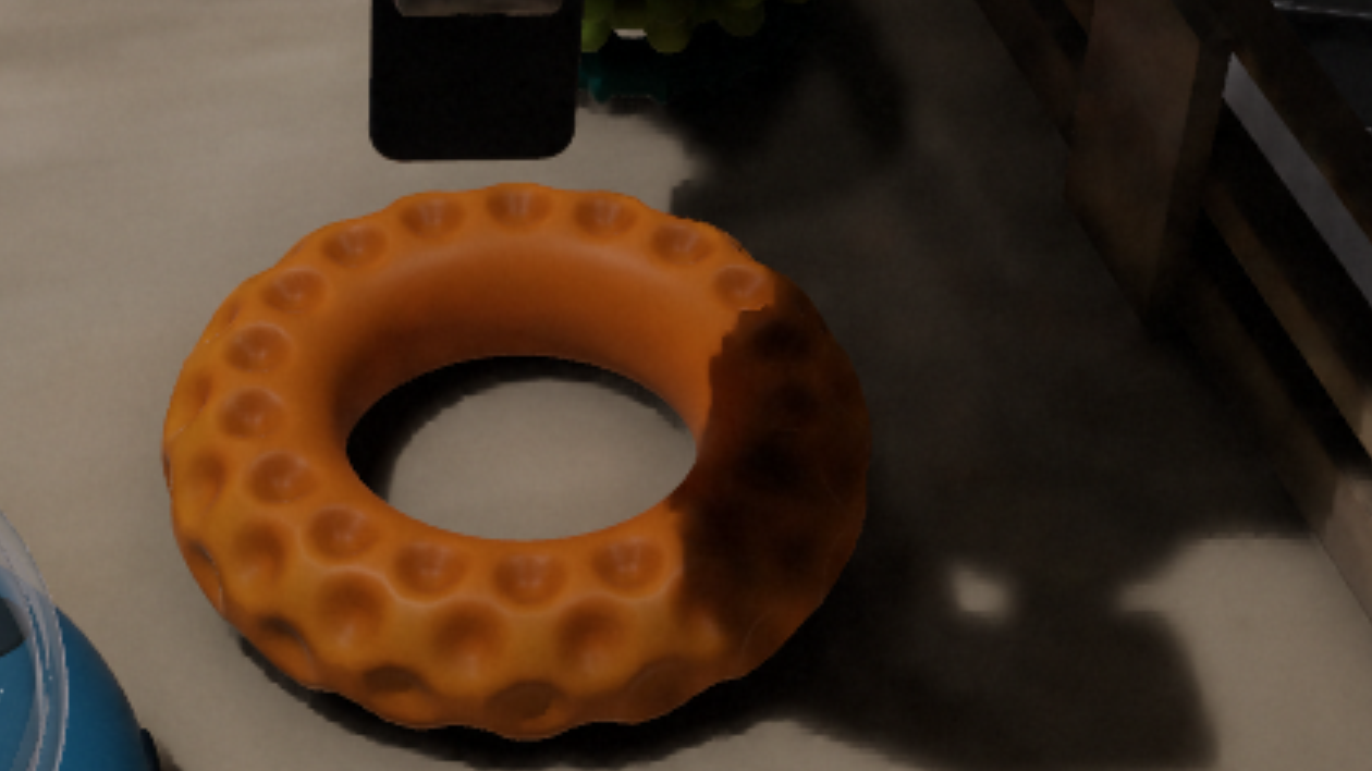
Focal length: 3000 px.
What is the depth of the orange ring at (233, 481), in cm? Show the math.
Actual size ≈ 8.7 cm
Opposite edges: (163, 425), (865, 495)
Size in the image = √((865 - 163)² + (495 - 425)²) = 705 px
Depth = focal length × actual size / size in the image = 3000 × 8.7 / 705 = 37.0 cm
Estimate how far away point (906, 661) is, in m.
0.374
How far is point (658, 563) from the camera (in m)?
0.353
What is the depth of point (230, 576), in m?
0.354
